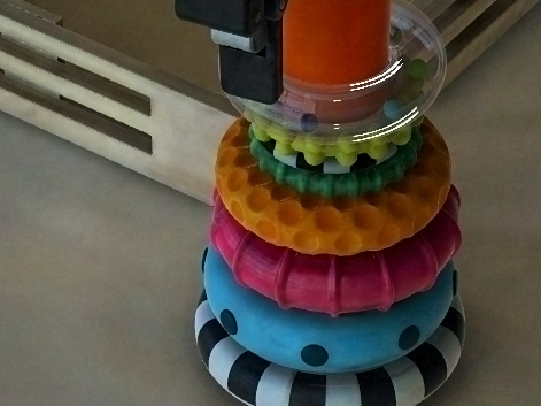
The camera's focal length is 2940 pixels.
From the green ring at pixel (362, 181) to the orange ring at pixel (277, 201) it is 3.2 centimetres.
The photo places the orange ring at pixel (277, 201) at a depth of 107.5 centimetres.
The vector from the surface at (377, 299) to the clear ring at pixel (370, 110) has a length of 8.2 centimetres.
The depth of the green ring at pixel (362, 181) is 107.4 centimetres.
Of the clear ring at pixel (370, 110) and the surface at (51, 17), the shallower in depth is the clear ring at pixel (370, 110).
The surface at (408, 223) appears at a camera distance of 107.8 centimetres.
